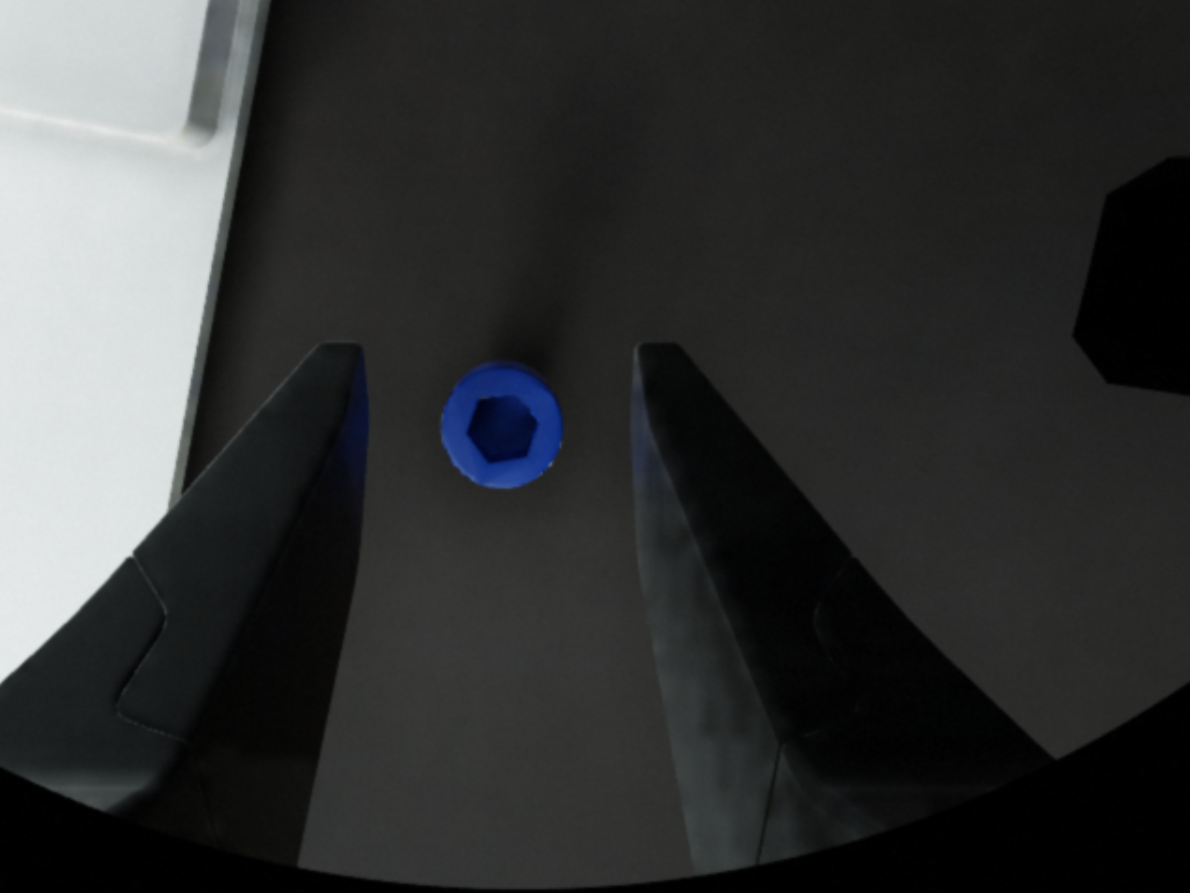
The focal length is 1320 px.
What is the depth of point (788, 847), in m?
0.08
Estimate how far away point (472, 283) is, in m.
0.17
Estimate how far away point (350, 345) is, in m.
0.12
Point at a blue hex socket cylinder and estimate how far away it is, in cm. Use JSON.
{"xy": [506, 444], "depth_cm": 14.2}
